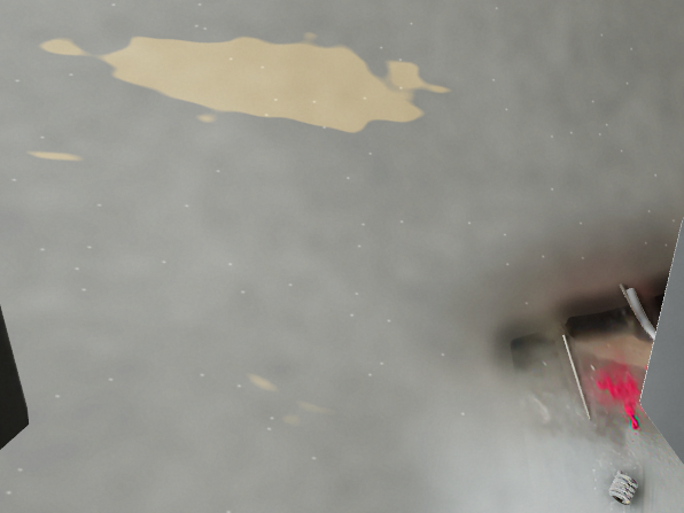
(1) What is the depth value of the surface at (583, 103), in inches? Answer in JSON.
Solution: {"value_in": 39.9}
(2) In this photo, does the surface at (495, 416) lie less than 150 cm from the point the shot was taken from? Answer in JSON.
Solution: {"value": true}
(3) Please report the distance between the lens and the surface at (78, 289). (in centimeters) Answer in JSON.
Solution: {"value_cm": 84.0}
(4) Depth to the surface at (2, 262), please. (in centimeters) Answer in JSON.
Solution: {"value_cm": 85.1}
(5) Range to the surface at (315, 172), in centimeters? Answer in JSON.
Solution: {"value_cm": 93.2}
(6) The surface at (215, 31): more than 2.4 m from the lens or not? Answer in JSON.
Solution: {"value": false}
